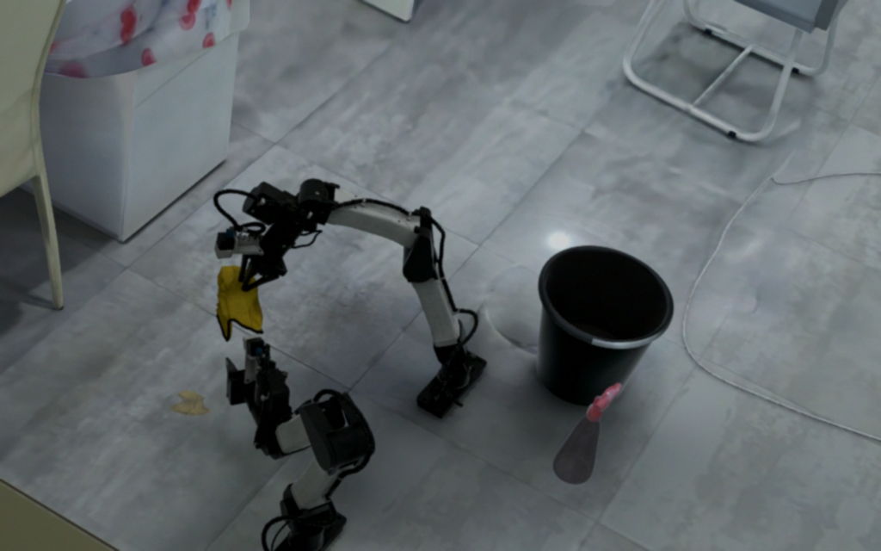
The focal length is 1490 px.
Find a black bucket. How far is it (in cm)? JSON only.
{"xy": [594, 317], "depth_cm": 340.6}
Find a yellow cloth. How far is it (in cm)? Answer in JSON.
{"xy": [230, 292], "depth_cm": 301.1}
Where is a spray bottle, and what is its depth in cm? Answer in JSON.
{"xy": [582, 454], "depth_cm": 308.1}
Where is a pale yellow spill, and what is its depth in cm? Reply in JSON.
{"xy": [190, 403], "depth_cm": 311.5}
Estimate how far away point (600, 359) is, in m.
3.160
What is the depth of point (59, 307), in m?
3.245
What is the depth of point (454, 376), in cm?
320.2
